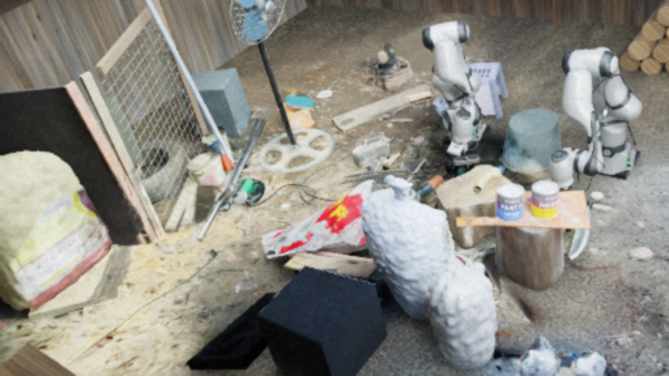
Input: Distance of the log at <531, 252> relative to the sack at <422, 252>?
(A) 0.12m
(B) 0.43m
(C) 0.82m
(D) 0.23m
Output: B
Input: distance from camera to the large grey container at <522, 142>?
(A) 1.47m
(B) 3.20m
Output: B
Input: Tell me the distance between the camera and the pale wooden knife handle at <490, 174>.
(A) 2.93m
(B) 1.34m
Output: A
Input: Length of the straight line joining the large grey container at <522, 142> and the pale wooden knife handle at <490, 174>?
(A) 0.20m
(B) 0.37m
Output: B
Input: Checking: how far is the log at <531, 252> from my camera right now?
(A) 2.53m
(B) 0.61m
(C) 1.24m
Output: A
